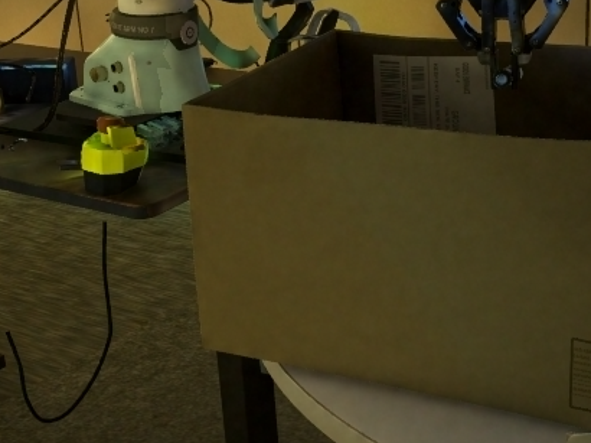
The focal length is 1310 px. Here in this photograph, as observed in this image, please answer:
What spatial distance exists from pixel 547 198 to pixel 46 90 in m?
1.209

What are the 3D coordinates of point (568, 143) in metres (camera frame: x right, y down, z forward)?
(0.231, -0.066, 1.106)

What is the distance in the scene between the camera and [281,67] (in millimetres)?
1453

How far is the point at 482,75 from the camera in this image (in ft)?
4.890

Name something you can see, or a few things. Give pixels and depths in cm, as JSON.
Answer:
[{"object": "stop button", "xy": [104, 175], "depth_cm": 169.5}]

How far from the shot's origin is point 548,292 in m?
1.153

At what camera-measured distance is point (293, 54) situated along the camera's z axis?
1473mm

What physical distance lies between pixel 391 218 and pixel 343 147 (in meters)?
0.078

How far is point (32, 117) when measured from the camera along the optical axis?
6.674ft

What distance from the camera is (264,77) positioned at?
4.666 feet

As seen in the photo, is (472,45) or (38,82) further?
(38,82)

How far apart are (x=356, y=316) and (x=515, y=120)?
0.358 m

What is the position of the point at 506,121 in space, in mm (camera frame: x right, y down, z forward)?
(240, -113, 1492)

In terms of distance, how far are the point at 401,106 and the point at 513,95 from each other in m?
0.141

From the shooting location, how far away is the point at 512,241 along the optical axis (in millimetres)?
1155

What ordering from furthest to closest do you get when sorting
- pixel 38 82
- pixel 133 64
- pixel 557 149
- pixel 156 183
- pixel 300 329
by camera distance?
1. pixel 38 82
2. pixel 133 64
3. pixel 156 183
4. pixel 300 329
5. pixel 557 149

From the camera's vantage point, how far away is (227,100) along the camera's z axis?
1.354 meters

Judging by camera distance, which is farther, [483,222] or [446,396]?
[446,396]
